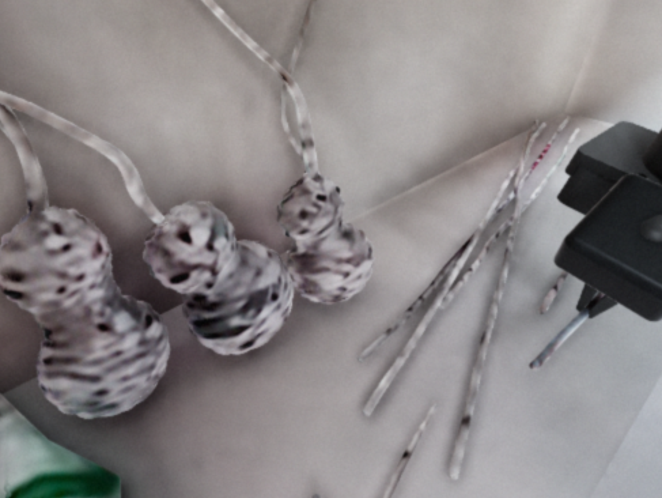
Could you estimate how far the woven gourd at (97, 329) is from the camera? 196 mm from the camera.
How far back from the lens is the rolled paper strip at (390, 372)? Close to 257 mm.
Find the distance between the thin grey rod at (566, 329) and the camera. It's roughly 275 mm from the lens.
I need to know which of point (181, 336) and point (417, 11) is farther from the camera. Point (417, 11).
